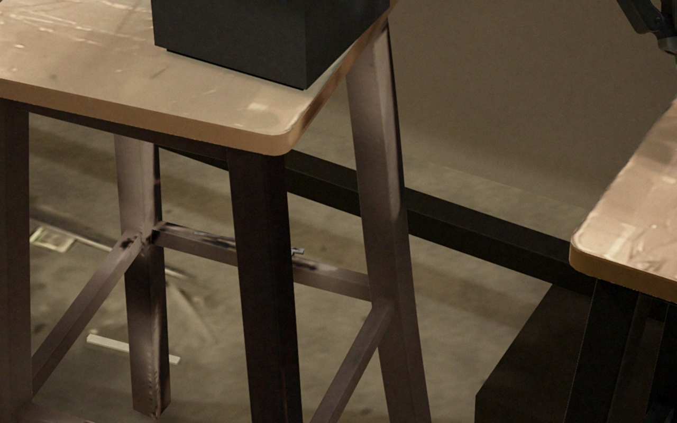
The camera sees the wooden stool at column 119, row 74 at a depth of 137 centimeters.
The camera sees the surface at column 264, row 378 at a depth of 144 centimeters.
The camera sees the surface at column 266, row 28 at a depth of 132 centimeters.
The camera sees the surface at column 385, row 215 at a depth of 163 centimeters.
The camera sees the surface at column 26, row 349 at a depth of 156 centimeters.
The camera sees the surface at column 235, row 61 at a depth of 136 centimeters.
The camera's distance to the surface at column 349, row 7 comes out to 137 centimeters.
